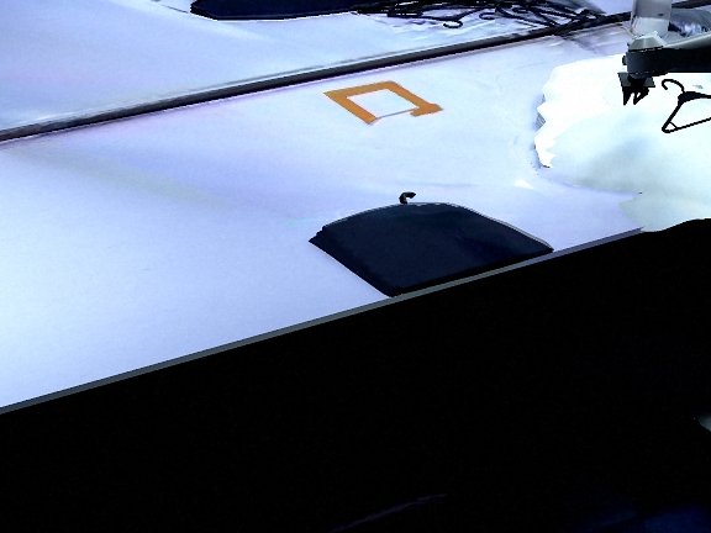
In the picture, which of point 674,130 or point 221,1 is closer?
point 674,130

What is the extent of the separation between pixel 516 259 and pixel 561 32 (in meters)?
1.578

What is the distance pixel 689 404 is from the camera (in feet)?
14.645

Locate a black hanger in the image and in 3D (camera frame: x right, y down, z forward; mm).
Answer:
(684, 98), at (1056, -541, 4533)

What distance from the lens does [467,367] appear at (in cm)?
465.7

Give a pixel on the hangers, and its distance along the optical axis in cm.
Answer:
[412, 9], 543.6 cm

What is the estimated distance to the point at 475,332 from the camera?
15.076ft

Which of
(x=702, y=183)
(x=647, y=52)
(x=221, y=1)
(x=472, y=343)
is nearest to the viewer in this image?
(x=647, y=52)

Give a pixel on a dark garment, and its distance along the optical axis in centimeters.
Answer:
(374, 253), 384.9 centimeters

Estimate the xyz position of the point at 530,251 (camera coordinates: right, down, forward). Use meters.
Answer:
(0.487, -0.043, 3.929)

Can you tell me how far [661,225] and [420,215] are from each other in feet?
2.334

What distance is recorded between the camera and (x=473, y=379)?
15.418 feet

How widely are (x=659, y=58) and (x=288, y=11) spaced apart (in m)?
2.058

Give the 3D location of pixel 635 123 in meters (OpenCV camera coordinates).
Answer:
(0.878, -0.448, 4.435)

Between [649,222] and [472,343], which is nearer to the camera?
[649,222]

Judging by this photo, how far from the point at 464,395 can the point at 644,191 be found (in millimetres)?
949

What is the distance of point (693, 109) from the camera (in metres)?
4.536

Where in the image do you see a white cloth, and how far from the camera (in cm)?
(558, 115), 458.3 cm

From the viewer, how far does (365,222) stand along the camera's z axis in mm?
3966

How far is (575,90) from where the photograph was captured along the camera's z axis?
4.662 meters

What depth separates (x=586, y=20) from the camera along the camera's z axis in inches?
209.90
